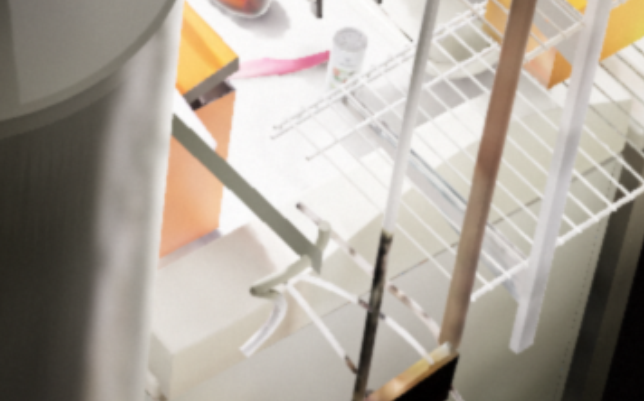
[request] How far from the camera would you say the surface at 219,114 is (m)?
[reply] 4.04m
[request] From this vantage point, how far off is the pink utensil @ 254,71 (m)?
[reply] 4.36m
[request] Report the depth value at the surface at 243,275. In m, please.
[reply] 4.08m
[request] camera to the surface at 389,18 distance pls
In m, please.
[reply] 4.43m
